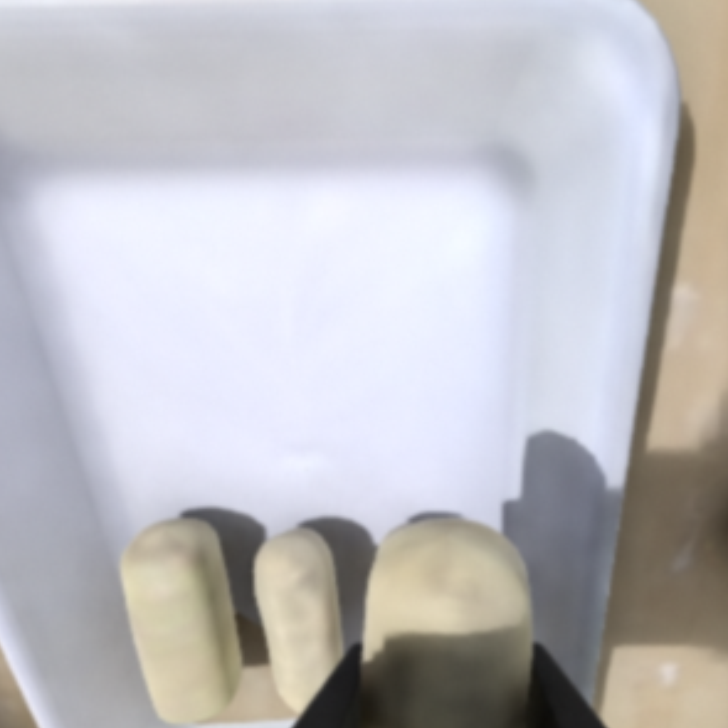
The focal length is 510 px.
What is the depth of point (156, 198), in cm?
12.3
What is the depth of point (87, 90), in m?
0.101
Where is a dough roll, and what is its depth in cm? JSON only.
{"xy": [440, 662], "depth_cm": 7.0}
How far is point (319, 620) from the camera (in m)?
0.143
